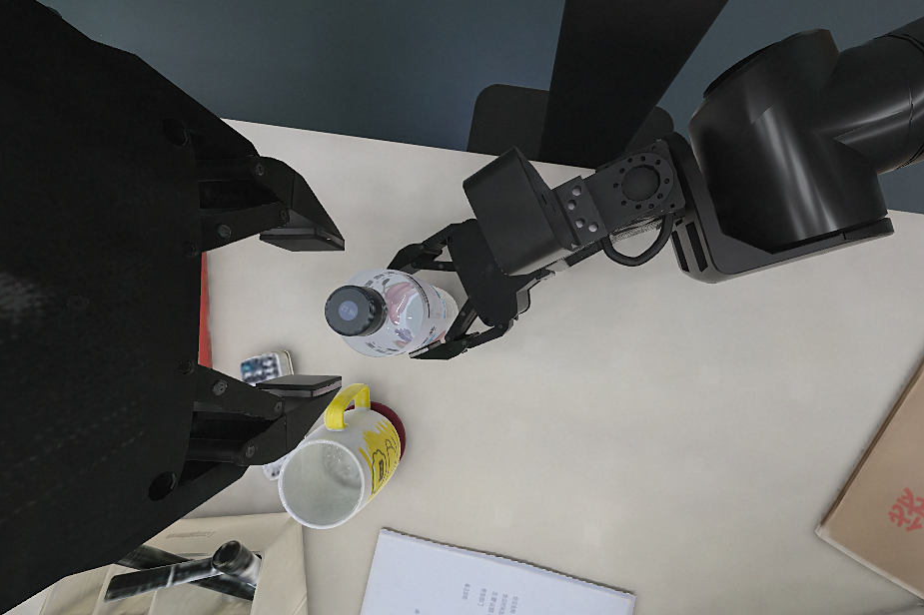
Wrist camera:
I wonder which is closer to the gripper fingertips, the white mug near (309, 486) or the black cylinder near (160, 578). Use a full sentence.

Measured against the white mug and the black cylinder near (160, 578), the gripper tips sit closer to the white mug.

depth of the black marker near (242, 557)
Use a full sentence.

From the lens, the black marker near (242, 557) is about 0.294 m away.

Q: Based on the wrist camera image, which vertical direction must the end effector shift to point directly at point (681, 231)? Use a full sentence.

In the wrist camera image, pointing straight at point (681, 231) requires the gripper to move up.

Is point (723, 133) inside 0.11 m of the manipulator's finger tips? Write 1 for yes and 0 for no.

0

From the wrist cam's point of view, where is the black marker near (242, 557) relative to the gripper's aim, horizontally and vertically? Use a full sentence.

The gripper is lined up with the black marker near (242, 557) once it moves 0.157 m left and 0.229 m down.

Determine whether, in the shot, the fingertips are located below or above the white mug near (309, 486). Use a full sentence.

The fingertips appear above the white mug near (309, 486) in the shot.

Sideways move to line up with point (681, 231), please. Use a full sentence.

To line the gripper up with point (681, 231), it needs to move 0.220 m right.

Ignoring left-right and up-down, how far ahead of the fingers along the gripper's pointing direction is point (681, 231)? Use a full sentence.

Measured along the approach axis, the fingertips are short of point (681, 231) by 0.076 m.

